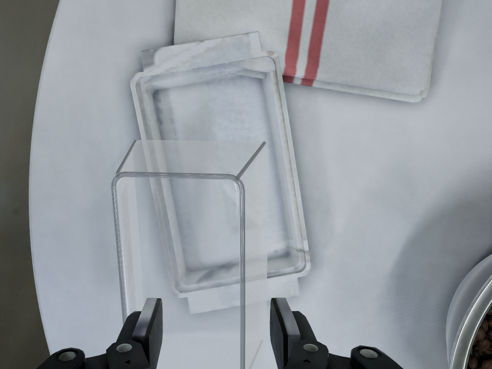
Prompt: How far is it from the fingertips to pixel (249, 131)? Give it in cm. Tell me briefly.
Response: Looks like 13.8 cm.

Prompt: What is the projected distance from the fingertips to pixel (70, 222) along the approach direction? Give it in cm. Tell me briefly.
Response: Approx. 10.7 cm.

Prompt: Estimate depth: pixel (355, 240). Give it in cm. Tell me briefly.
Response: Its depth is about 30.2 cm.

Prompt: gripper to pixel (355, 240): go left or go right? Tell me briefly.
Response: Right, I think.

